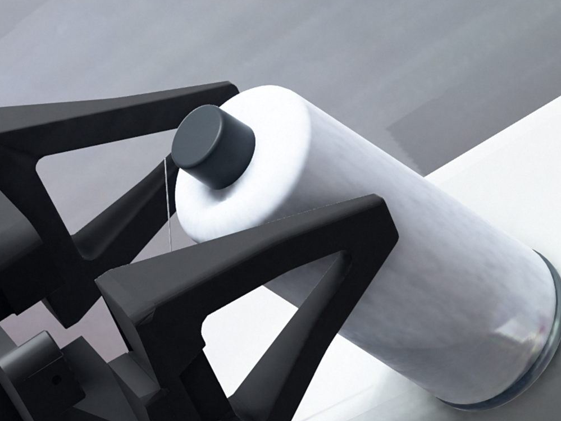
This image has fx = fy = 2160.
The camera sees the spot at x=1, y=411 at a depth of twenty inches.
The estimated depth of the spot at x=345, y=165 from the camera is twenty-one inches.
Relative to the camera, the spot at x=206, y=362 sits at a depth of twenty inches.
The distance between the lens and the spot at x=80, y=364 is twenty-two inches.
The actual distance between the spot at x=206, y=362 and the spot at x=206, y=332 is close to eight inches.
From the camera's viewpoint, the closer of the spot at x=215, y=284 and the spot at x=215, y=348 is the spot at x=215, y=284.
